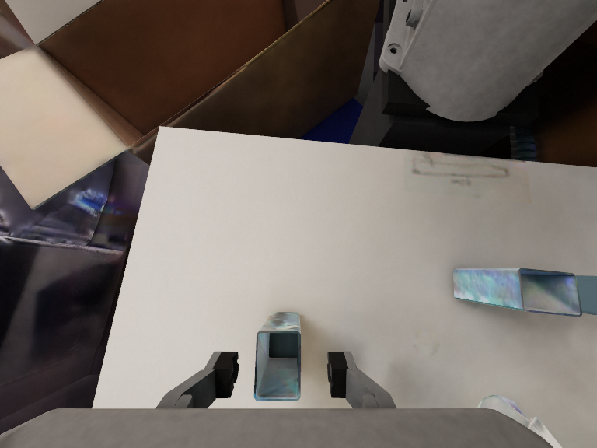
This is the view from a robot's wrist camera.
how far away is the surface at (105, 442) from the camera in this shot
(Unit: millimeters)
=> 76
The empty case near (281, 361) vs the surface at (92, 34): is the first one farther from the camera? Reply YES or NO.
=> NO
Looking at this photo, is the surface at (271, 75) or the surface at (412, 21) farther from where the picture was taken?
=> surface at (271, 75)
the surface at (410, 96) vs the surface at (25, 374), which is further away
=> surface at (25, 374)
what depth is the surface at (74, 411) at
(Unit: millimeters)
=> 88
